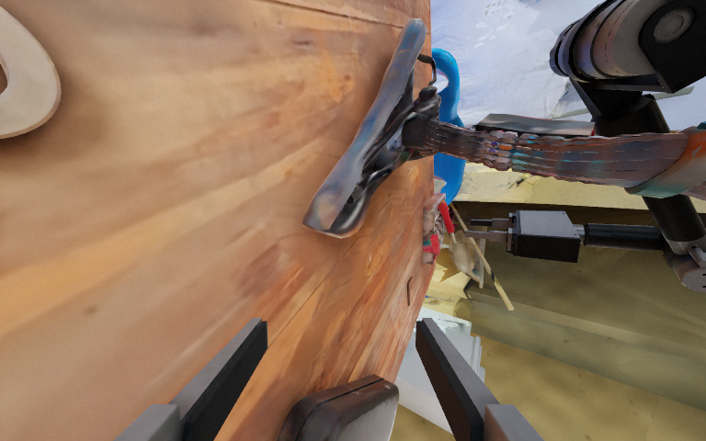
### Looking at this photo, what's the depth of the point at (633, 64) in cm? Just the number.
17.6

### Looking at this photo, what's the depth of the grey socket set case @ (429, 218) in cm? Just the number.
49.2

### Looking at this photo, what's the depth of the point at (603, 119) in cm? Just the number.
27.6

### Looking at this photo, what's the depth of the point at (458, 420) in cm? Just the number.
5.7

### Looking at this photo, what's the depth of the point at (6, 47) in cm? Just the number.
6.2

